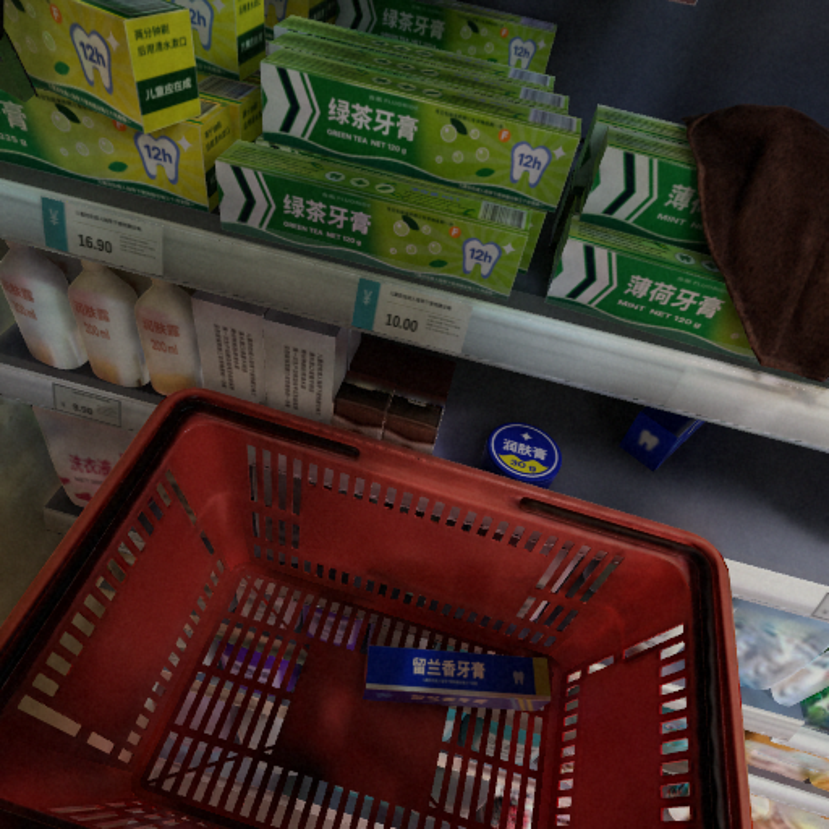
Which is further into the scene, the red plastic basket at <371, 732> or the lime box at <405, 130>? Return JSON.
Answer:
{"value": "red plastic basket"}
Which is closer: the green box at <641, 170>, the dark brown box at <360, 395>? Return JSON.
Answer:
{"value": "green box"}
